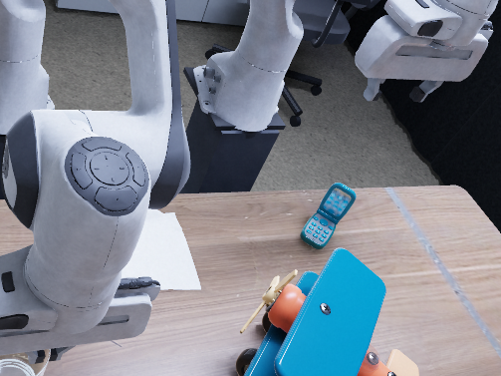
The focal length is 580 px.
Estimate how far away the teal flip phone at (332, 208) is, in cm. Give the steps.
Physical size: about 12.2 cm
Opposite edges: (308, 245), (347, 187)
Size in the image = sqrt((347 - 308)^2 + (245 - 187)^2) = 70 px
Distance from the camera = focal length * physical size / size in the image = 580 * 12.2 / 70 = 101.1 cm
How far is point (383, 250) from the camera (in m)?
1.08
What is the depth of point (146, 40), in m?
0.54
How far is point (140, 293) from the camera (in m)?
0.60
